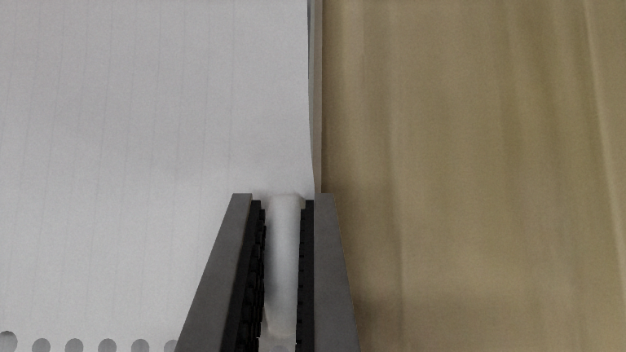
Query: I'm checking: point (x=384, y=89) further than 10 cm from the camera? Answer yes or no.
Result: Yes.
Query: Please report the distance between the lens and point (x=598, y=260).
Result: 16.3 cm.
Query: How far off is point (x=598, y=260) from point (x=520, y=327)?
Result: 4.0 cm.
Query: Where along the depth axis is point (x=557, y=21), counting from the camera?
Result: 18.1 cm.
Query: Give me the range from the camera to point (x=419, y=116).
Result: 17.4 cm.
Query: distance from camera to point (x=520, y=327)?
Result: 15.8 cm.
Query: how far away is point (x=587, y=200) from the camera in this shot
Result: 16.7 cm.
